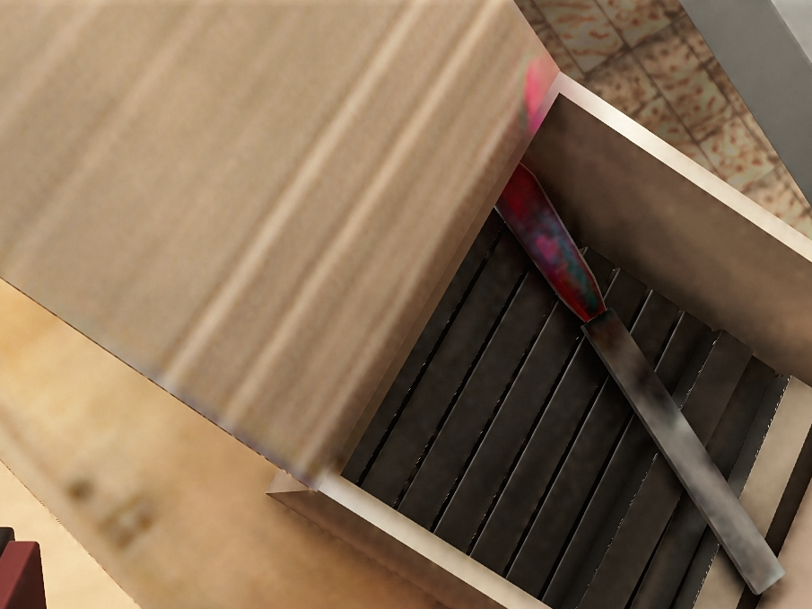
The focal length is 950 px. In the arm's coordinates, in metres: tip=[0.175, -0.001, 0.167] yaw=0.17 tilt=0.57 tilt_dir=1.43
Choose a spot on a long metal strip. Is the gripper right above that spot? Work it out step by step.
Long metal strip: pixel (782, 419)
Where the gripper would land: (229, 519)
Offset right in the image ≈ 0.181 m
Offset up in the image ≈ 0.033 m
Image right, in the arm's axes = (cos(yaw), sin(yaw)) = (cos(0.17), sin(0.17)) = (0.986, 0.169)
Image up, in the arm's axes = (-sin(yaw), cos(yaw)) = (-0.169, 0.986)
Move = offset right × image right + offset up × image up = 0.181 × (0.986, 0.169) + 0.033 × (-0.169, 0.986) = (0.173, 0.063) m
Target = tip + move = (0.175, -0.001) + (0.173, 0.063) = (0.348, 0.062) m
Distance to move = √(0.173² + 0.063²) = 0.184 m
Lined up (within 0.02 m)? 0.184 ≥ 0.02, so no
